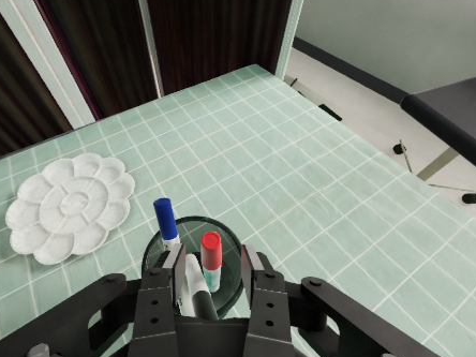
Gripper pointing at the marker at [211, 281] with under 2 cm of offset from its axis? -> No.
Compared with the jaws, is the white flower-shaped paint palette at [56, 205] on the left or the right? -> left
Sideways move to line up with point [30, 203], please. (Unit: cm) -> left by 26.9
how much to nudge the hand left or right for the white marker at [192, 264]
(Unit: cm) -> left by 2.2
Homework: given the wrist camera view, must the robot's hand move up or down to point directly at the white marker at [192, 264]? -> down
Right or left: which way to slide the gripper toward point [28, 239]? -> left
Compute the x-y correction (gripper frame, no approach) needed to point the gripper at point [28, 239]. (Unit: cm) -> left by 25.0, then down by 4.5
